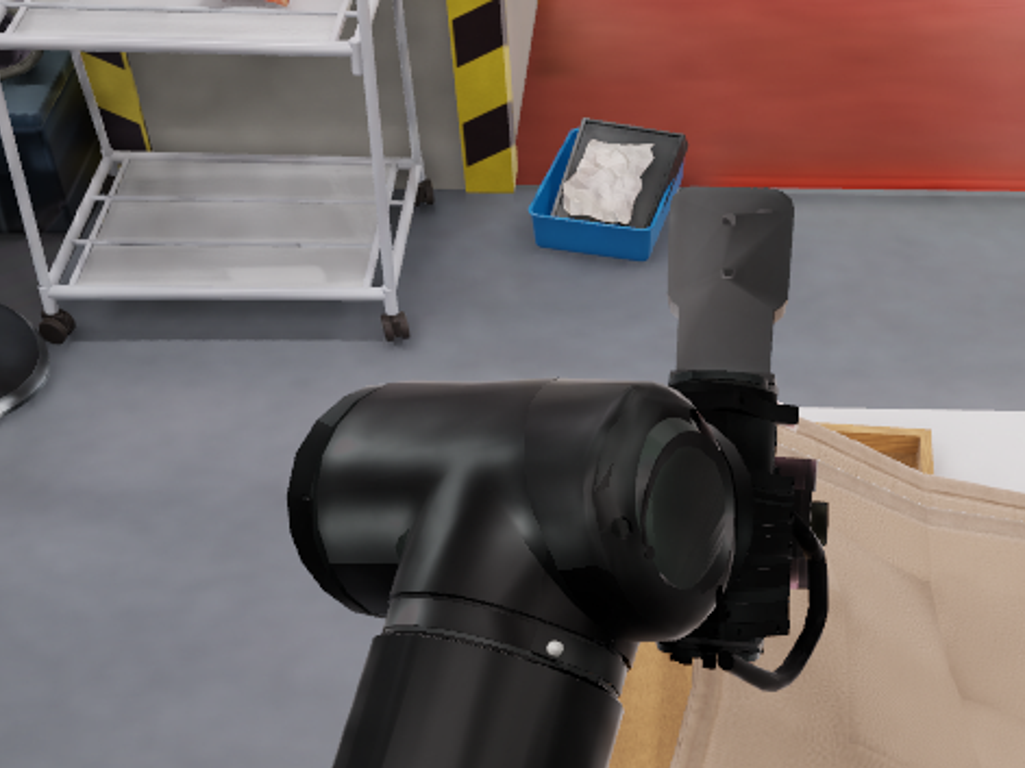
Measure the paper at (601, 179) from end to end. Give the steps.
Actual size: about 11.8 cm
Endpoints: (572, 177), (641, 184)
Size in the image = sqrt((641 - 572)^2 + (184 - 177)^2) = 69 px
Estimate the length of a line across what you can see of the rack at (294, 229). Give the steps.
Actual size: about 67.0 cm
Endpoints: (10, 172), (423, 169)
Size in the image = sqrt((423 - 10)^2 + (172 - 169)^2) = 413 px
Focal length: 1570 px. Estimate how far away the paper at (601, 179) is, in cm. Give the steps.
Depth = focal length * actual size / size in the image = 1570 * 11.8 / 69 = 268.5 cm
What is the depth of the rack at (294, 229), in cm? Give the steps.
Depth = focal length * actual size / size in the image = 1570 * 67.0 / 413 = 254.7 cm
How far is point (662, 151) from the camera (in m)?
2.688
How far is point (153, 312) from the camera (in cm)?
252.3
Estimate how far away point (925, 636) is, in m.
0.897
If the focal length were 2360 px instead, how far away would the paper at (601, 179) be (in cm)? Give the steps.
Depth = focal length * actual size / size in the image = 2360 * 11.8 / 69 = 403.6 cm
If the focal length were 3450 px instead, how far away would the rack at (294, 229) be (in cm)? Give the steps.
Depth = focal length * actual size / size in the image = 3450 * 67.0 / 413 = 559.7 cm
